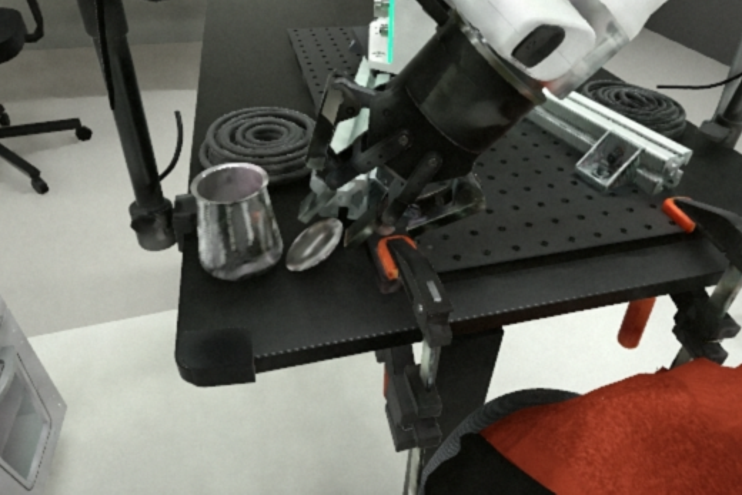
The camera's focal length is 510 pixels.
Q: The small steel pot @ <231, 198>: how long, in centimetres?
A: It comes to about 8.7 centimeters.
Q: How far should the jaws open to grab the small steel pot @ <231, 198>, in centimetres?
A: Best guess: 5.3 centimeters.
